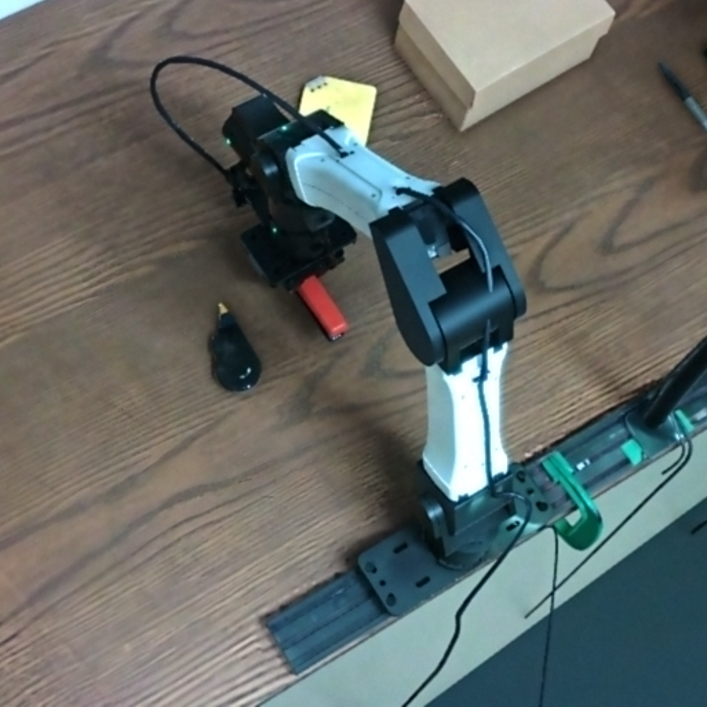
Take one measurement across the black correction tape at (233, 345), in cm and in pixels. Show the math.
Actual size ~ 8.7 cm
Opposite edges: (232, 315), (241, 394)
Apparent size = sqrt((241 - 232)**2 + (394 - 315)**2) = 80 px
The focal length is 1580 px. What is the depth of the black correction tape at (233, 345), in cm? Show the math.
Depth = focal length * actual size / apparent size = 1580 * 8.7 / 80 = 171.8 cm
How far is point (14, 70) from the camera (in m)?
1.772
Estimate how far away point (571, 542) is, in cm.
169.5
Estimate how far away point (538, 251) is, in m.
1.751
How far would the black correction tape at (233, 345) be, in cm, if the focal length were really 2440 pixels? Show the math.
Depth = focal length * actual size / apparent size = 2440 * 8.7 / 80 = 265.4 cm
